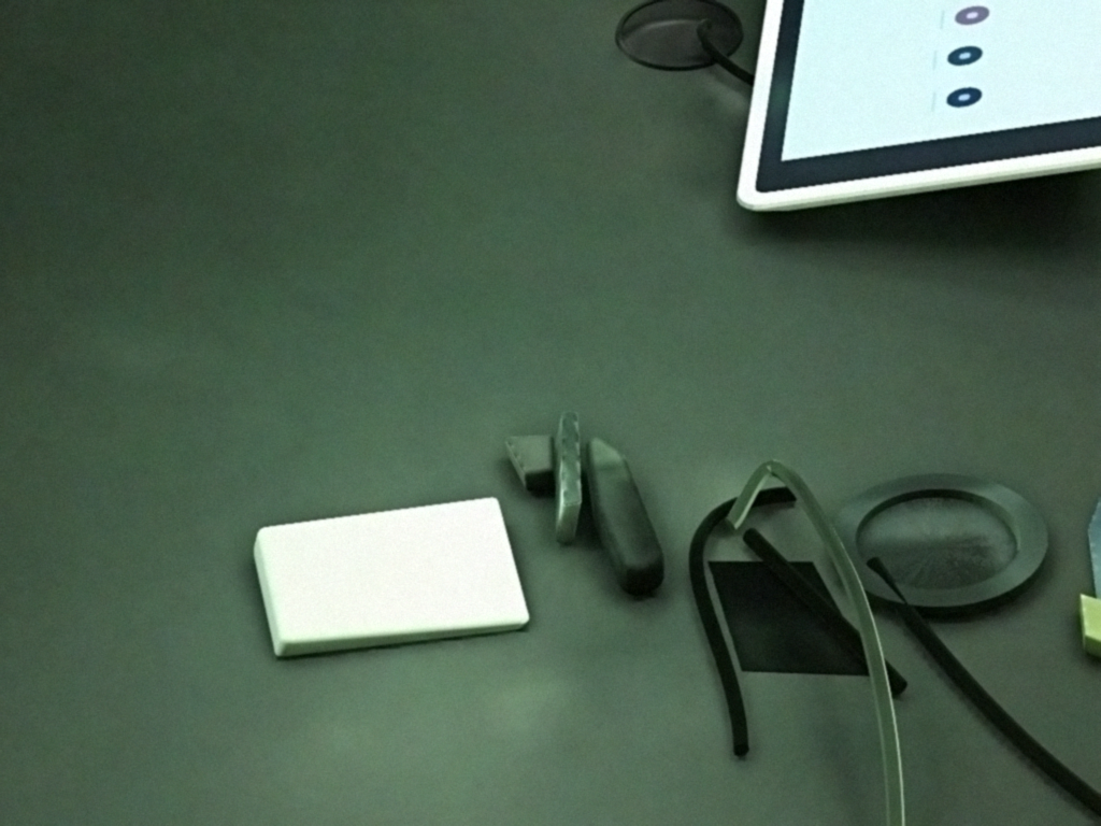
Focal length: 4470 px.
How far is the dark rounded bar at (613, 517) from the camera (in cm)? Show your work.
Physical size: about 2.2 cm
Endpoints: (595, 525), (645, 506)
Size in pixels = sqrt((645 - 595)^2 + (525 - 506)^2) = 53 px
Depth = focal length * physical size / size in pixels = 4470 * 2.2 / 53 = 185.5 cm
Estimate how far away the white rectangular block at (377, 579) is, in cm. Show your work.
Physical size: about 9.8 cm
Endpoints: (262, 595), (513, 562)
Size in pixels = sqrt((513 - 262)^2 + (595 - 562)^2) = 253 px
Depth = focal length * physical size / size in pixels = 4470 * 9.8 / 253 = 173.1 cm
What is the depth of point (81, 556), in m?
1.76
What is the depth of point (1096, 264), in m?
1.89
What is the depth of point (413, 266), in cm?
190.1
